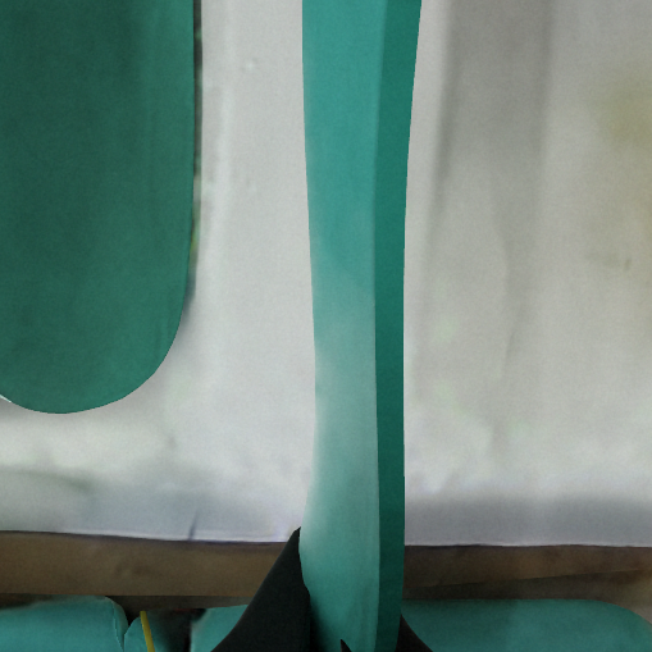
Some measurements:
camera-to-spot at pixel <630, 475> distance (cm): 18.0
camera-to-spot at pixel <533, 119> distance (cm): 14.2
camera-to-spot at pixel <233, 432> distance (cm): 16.3
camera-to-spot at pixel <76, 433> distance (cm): 15.1
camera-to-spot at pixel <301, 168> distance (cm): 14.1
